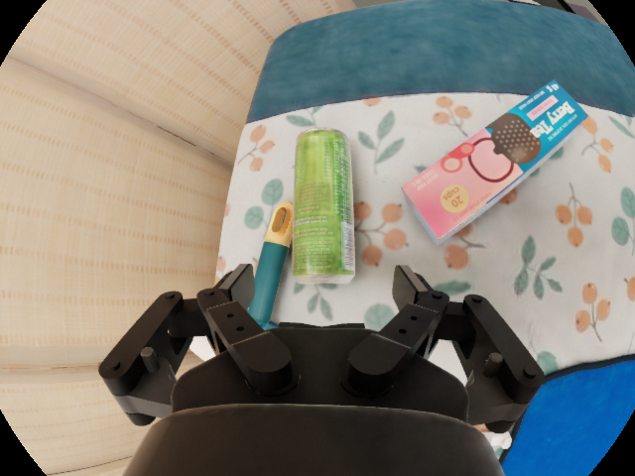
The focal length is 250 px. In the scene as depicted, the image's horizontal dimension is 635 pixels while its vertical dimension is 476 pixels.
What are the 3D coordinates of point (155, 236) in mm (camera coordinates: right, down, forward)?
(-324, -3, 425)

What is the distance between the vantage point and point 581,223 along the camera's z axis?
0.467ft

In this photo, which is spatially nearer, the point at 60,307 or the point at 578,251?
the point at 578,251

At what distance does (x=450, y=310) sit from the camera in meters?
0.095

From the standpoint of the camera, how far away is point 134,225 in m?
0.384

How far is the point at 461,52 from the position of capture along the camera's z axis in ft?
0.710

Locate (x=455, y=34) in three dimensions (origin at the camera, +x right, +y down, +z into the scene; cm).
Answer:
(19.0, -27.9, 22.1)

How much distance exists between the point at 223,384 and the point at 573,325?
281 mm

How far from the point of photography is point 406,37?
0.253 metres

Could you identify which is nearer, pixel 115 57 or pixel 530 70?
pixel 530 70

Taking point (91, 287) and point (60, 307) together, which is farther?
point (91, 287)

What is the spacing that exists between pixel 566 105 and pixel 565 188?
0.082 meters

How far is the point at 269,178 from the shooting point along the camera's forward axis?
30.4 centimetres

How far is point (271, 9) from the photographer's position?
0.312 metres

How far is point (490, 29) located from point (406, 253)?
1.138ft

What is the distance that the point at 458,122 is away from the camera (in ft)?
0.694

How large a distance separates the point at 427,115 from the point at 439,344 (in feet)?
0.759
